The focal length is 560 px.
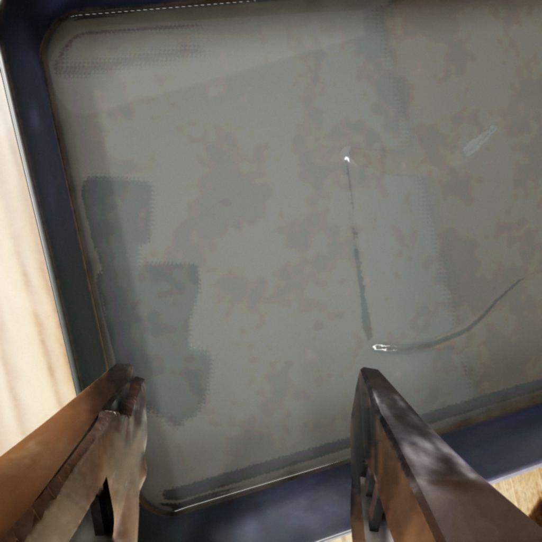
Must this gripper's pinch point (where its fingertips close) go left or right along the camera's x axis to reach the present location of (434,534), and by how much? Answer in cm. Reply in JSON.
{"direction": "right", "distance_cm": 1.9}

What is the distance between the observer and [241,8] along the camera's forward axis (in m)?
0.19

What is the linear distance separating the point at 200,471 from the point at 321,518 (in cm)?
4.5

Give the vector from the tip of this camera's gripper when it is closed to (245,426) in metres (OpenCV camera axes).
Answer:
(-0.005, 0.034, 0.104)

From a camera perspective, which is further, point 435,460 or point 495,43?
point 495,43

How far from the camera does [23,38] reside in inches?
6.15

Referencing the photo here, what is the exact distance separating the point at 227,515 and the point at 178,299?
0.08 meters

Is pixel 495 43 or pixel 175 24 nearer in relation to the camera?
pixel 175 24

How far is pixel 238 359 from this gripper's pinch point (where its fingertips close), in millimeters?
101

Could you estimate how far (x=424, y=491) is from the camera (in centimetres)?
5.9

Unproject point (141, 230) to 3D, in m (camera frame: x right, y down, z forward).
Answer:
(-0.043, -0.013, 0.186)

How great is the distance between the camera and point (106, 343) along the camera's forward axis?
7.30 inches

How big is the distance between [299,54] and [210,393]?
0.12m

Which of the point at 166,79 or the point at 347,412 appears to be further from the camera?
the point at 347,412

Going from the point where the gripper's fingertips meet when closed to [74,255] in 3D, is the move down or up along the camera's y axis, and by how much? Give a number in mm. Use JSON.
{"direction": "up", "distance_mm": 27}

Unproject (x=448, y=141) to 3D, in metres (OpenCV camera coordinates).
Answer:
(0.068, -0.050, 0.214)

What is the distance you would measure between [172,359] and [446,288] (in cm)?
10.8

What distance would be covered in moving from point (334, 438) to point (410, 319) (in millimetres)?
54

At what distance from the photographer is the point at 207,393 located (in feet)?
0.65

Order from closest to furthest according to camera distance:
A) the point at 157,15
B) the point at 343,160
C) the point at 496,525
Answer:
the point at 496,525
the point at 157,15
the point at 343,160

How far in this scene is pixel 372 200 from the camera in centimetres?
20.6

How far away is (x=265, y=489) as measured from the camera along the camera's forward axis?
0.672 ft

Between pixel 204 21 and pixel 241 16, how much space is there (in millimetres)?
13

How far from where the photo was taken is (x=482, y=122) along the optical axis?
0.22m

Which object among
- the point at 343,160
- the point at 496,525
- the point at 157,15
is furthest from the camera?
the point at 343,160

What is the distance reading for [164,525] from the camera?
0.19 meters

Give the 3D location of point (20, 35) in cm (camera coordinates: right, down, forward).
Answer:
(-6.9, -6.5, 15.4)
